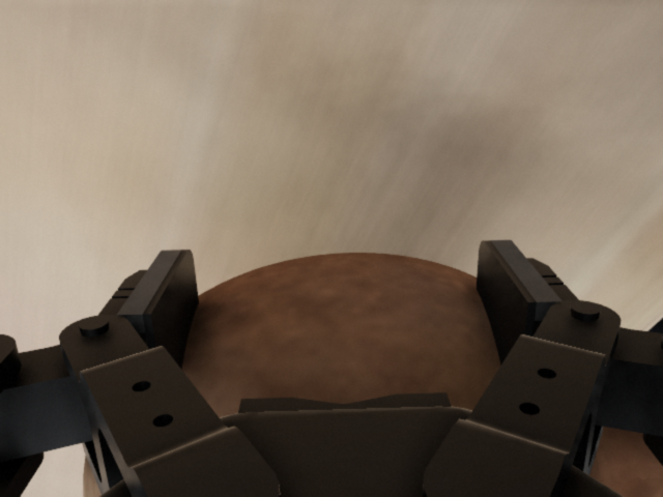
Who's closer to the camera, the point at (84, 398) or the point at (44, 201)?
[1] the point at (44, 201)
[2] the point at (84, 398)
[2] the point at (84, 398)
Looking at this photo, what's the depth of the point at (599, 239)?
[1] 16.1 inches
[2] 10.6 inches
[2] 10.6 inches
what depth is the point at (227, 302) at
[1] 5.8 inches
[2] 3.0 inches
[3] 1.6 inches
[1] 5.8 inches
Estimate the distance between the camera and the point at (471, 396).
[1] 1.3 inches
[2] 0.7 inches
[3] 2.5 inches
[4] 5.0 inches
[4] 5.0 inches
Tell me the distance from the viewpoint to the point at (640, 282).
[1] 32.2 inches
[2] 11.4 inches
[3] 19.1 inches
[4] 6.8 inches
[2] 11.4 inches
